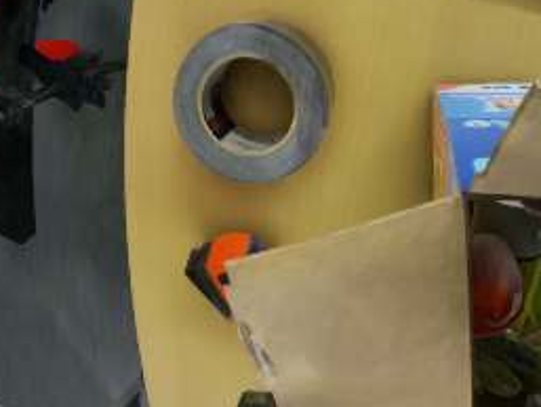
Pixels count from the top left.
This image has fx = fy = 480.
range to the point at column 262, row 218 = 0.451 metres
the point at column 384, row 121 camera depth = 0.382 metres
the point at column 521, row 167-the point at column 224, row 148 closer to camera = the point at column 521, row 167
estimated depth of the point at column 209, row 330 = 0.534 metres
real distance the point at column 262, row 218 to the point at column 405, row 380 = 0.278 metres
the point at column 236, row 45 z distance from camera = 0.340 metres
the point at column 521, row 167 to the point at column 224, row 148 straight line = 0.275 metres
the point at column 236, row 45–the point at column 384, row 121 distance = 0.137 metres
